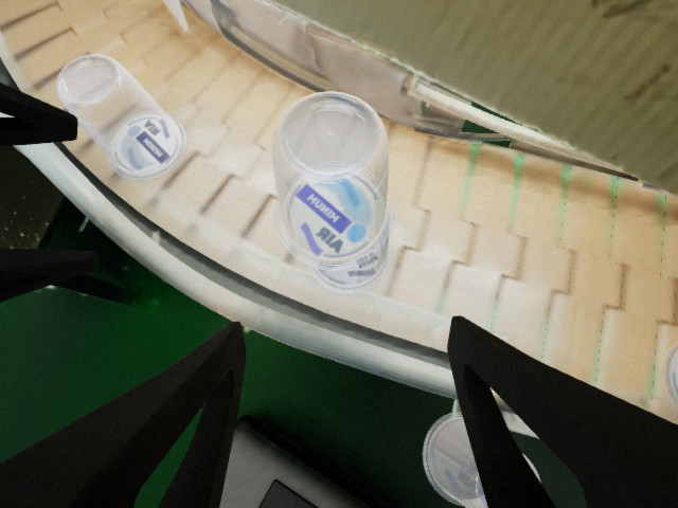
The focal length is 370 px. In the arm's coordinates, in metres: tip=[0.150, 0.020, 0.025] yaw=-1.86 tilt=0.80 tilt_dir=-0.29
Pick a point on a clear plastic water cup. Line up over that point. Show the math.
Clear plastic water cup: at (128, 115)
Where the gripper would land: (344, 347)
Offset right in the picture ≈ -0.142 m
Offset up in the picture ≈ 0.159 m
Picture right, in the arm's axes = (cos(yaw), sin(yaw)) = (cos(-1.86), sin(-1.86)) = (-0.285, -0.958)
Picture up, in the arm's axes = (-sin(yaw), cos(yaw)) = (0.958, -0.285)
Move = offset right × picture right + offset up × picture up = -0.142 × (-0.285, -0.958) + 0.159 × (0.958, -0.285) = (0.193, 0.091) m
Target = tip + move = (0.150, 0.020) + (0.193, 0.091) = (0.343, 0.111) m
Distance to move = √(0.193² + 0.091²) = 0.213 m
Lined up before the move (within 0.02 m)? 0.213 ≥ 0.02, so no
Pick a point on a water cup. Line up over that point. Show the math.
Water cup: at (332, 141)
Where the gripper would land: (344, 347)
Offset right in the picture ≈ -0.002 m
Offset up in the picture ≈ 0.073 m
Picture right, in the arm's axes = (cos(yaw), sin(yaw)) = (cos(-1.86), sin(-1.86)) = (-0.285, -0.958)
Picture up, in the arm's axes = (-sin(yaw), cos(yaw)) = (0.958, -0.285)
Move = offset right × picture right + offset up × picture up = -0.002 × (-0.285, -0.958) + 0.073 × (0.958, -0.285) = (0.071, -0.019) m
Target = tip + move = (0.150, 0.020) + (0.071, -0.019) = (0.221, 0.001) m
Distance to move = √(0.071² + (-0.019)²) = 0.073 m
Lined up before the move (within 0.02 m)? 0.073 ≥ 0.02, so no
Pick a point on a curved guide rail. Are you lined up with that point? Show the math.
Curved guide rail: at (212, 294)
Where the gripper would land: (344, 347)
Offset right in the picture ≈ -0.079 m
Offset up in the picture ≈ 0.034 m
Picture right, in the arm's axes = (cos(yaw), sin(yaw)) = (cos(-1.86), sin(-1.86)) = (-0.285, -0.958)
Picture up, in the arm's axes = (-sin(yaw), cos(yaw)) = (0.958, -0.285)
Move = offset right × picture right + offset up × picture up = -0.079 × (-0.285, -0.958) + 0.034 × (0.958, -0.285) = (0.055, 0.066) m
Target = tip + move = (0.150, 0.020) + (0.055, 0.066) = (0.205, 0.086) m
Distance to move = √(0.055² + 0.066²) = 0.086 m
Lined up (within 0.02 m)? 0.086 ≥ 0.02, so no
